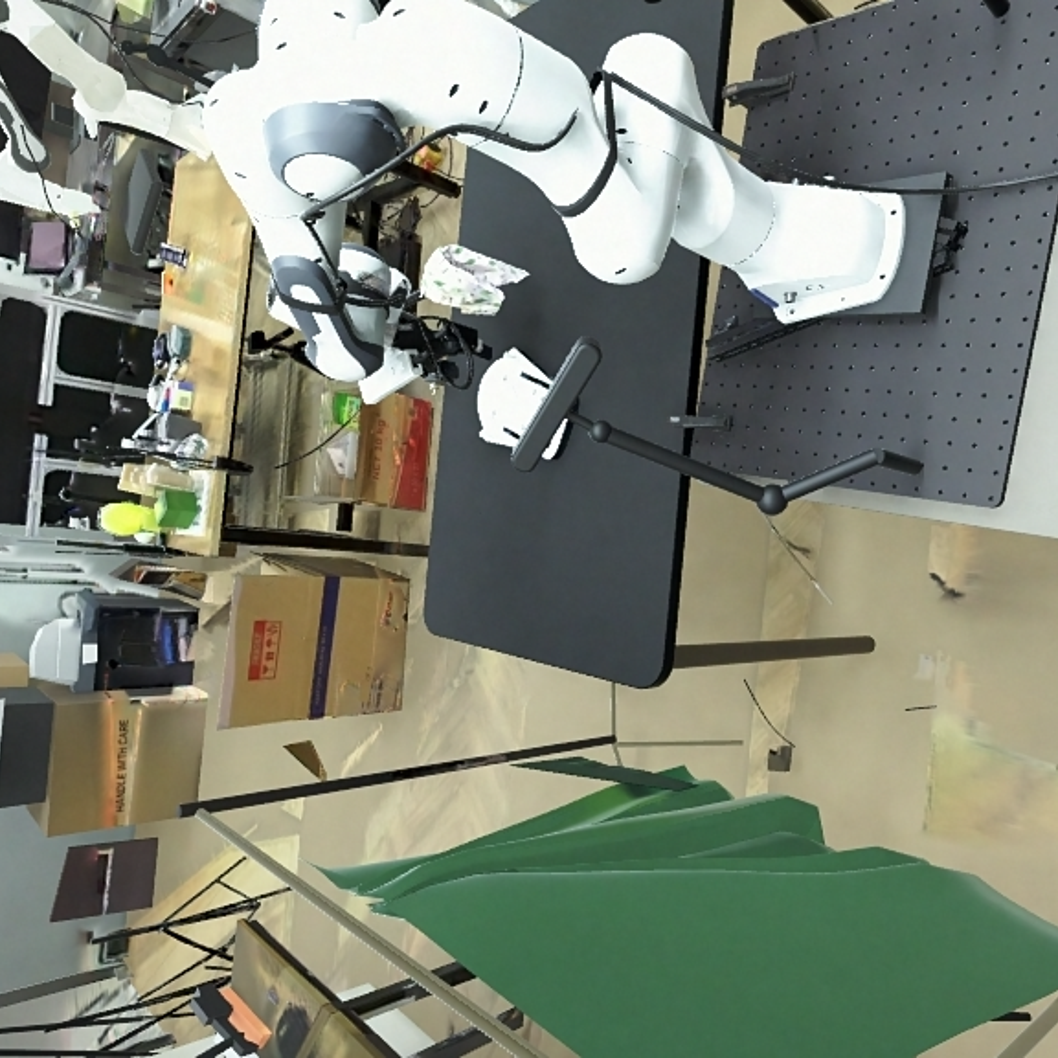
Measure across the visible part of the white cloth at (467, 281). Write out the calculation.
Actual size ≈ 13.9 cm
Edges: (426, 265), (502, 295)
Size in the image = sqrt((502 - 426)^2 + (295 - 265)^2) = 82 px
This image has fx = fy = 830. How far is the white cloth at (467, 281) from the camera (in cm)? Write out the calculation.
Depth = focal length * actual size / size in the image = 830 * 13.9 / 82 = 140.7 cm
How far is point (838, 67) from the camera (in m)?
1.154
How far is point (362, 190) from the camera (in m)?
0.753
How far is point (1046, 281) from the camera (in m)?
0.955
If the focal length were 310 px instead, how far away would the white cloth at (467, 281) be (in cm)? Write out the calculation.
Depth = focal length * actual size / size in the image = 310 * 13.9 / 82 = 52.5 cm
